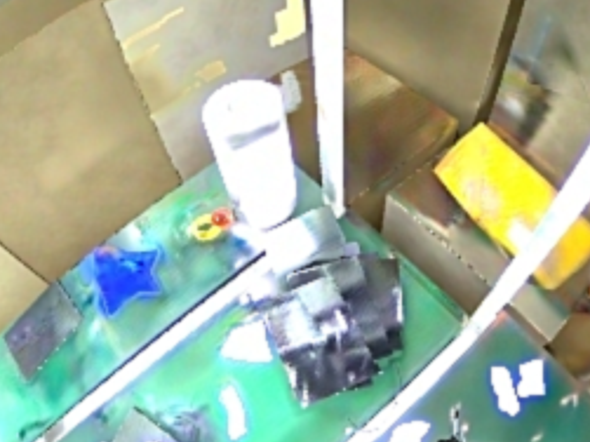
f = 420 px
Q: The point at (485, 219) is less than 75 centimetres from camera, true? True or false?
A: false
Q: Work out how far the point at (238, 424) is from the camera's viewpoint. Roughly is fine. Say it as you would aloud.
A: seventy-seven centimetres
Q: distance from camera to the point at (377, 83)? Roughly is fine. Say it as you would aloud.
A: one hundred fifty-two centimetres
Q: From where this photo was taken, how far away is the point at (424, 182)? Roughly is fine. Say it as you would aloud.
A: one hundred twenty-seven centimetres
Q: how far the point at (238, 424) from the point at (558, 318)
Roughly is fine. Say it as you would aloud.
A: eighty-eight centimetres
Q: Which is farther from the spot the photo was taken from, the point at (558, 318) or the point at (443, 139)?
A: the point at (443, 139)
